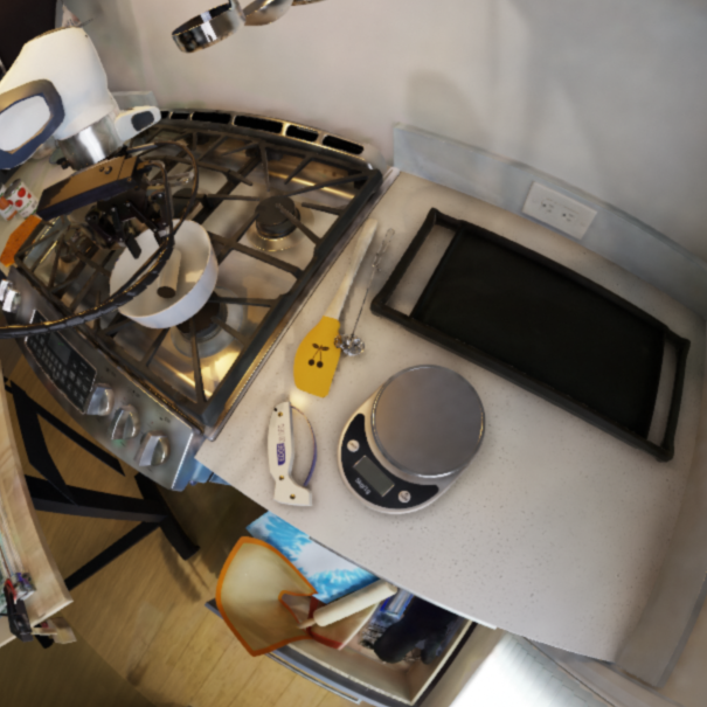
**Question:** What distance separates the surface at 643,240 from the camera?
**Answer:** 487 mm.

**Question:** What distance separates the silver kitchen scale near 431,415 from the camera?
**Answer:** 452 mm.

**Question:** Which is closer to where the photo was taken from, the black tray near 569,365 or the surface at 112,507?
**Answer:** The black tray near 569,365.

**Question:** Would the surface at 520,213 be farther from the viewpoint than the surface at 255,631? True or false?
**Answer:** False.

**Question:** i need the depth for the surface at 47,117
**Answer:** 241 mm.

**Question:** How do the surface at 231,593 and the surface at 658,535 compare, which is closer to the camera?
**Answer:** The surface at 658,535.

